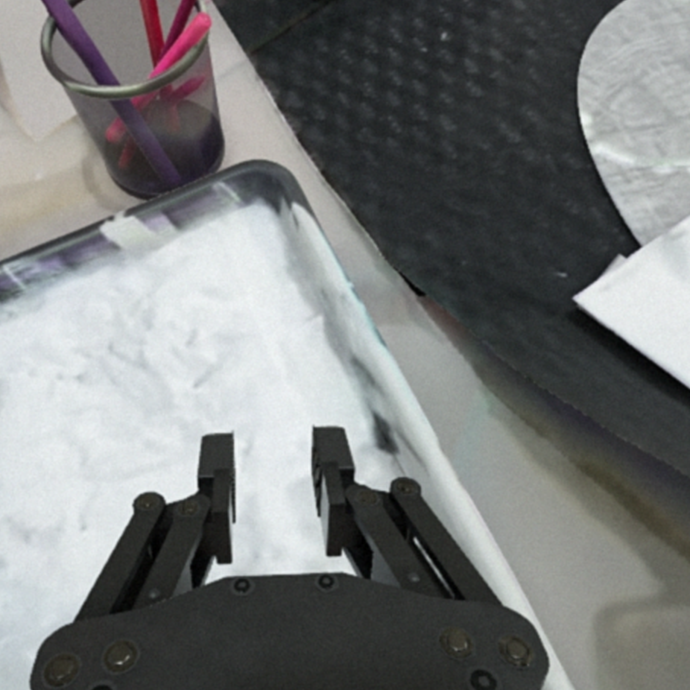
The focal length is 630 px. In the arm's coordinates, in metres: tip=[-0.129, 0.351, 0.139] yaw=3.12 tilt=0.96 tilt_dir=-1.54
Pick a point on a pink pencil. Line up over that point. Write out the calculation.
Pink pencil: pixel (186, 8)
Spot straight below the gripper: (292, 510)
Gap right in the image ≈ -0.037 m
Gap up in the image ≈ 0.255 m
Image right, in the arm's axes = (cos(yaw), sin(yaw)) = (cos(3.12), sin(3.12)) = (-1.000, 0.022)
Image up, in the arm's axes = (-sin(yaw), cos(yaw)) = (-0.022, -1.000)
Move = gap right × image right + gap up × image up = -0.037 × (-1.000, 0.022) + 0.255 × (-0.022, -1.000) = (0.031, -0.256) m
New position = tip + move = (-0.129, 0.351) + (0.031, -0.256) = (-0.098, 0.095) m
Length of the move = √(0.031² + (-0.256)²) = 0.258 m
Lined up before moving (within 0.02 m)? 0.258 ≥ 0.02, so no
